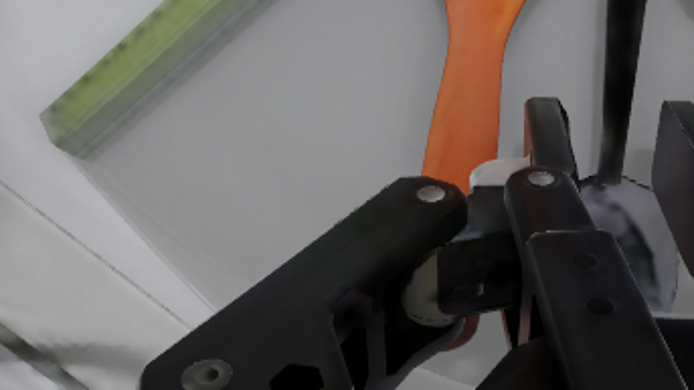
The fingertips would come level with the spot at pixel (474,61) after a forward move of 1.2 centimeters.
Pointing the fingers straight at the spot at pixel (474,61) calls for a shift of 3.0 centimeters to the left and 1.3 centimeters up.
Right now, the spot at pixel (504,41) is 3.2 centimeters from the gripper tips.
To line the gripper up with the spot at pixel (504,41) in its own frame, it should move 2.3 centimeters to the left and 1.8 centimeters up.
